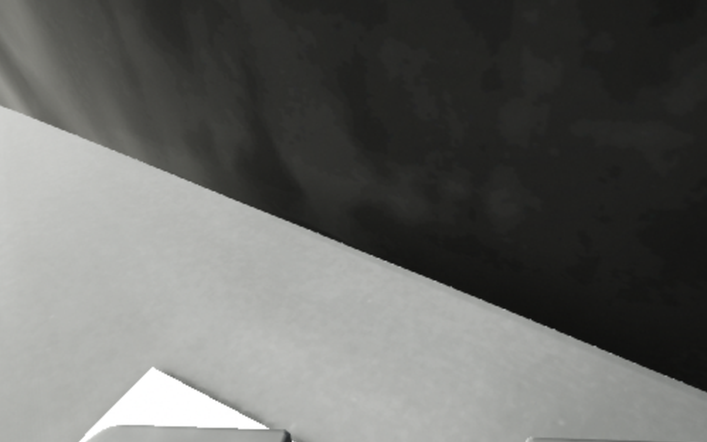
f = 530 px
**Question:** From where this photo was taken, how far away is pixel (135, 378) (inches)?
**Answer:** Approximately 11.1 in.

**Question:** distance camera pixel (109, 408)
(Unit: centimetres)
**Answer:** About 26.8 cm.

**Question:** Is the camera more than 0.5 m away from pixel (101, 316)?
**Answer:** No.

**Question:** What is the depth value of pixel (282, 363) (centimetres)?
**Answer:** I'd say 28.3 cm.

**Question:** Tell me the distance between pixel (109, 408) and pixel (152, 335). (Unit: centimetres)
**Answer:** Just about 4.8 cm.

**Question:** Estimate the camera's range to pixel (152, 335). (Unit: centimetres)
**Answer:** Roughly 30.4 cm.

